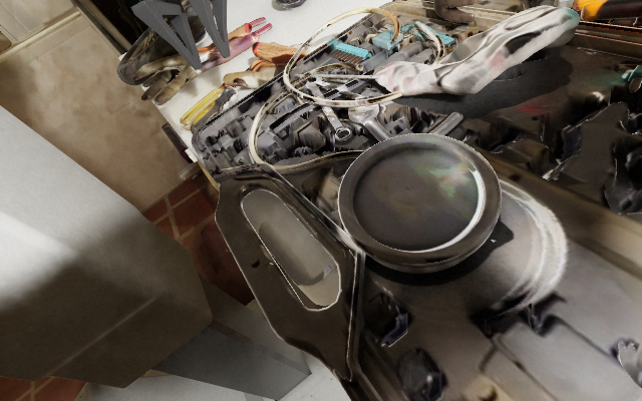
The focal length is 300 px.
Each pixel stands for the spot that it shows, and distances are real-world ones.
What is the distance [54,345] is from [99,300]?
0.069m

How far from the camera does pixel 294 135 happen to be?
1.118ft

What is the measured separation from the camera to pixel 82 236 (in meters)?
0.305

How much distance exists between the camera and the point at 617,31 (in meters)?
0.259

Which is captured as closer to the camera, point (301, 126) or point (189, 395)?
point (301, 126)

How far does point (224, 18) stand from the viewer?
0.346 meters

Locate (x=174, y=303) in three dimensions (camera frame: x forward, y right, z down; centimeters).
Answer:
(38.9, -18.8, 13.2)

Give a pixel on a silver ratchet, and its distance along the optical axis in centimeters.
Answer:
(360, 116), 30.8 centimeters

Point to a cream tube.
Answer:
[286,80]

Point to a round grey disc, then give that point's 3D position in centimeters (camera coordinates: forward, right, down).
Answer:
(385,202), at (21.2, 4.5, 0.1)

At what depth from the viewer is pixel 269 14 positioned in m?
0.690

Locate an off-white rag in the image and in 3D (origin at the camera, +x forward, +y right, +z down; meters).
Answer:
(484, 64), at (0.246, 0.132, -0.110)

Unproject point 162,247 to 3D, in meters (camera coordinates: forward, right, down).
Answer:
(0.456, -0.238, 0.070)

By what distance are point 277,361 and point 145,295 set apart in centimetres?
43.4

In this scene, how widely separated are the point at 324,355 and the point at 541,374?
0.111m

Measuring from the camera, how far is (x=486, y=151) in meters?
0.242

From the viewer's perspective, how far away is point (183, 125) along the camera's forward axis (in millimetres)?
458

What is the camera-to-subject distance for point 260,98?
40.5 cm

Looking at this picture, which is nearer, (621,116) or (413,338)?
(413,338)

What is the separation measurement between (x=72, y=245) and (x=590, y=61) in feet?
1.615

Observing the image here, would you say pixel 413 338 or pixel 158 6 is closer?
pixel 413 338

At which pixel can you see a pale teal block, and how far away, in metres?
(383,40), 0.384 metres
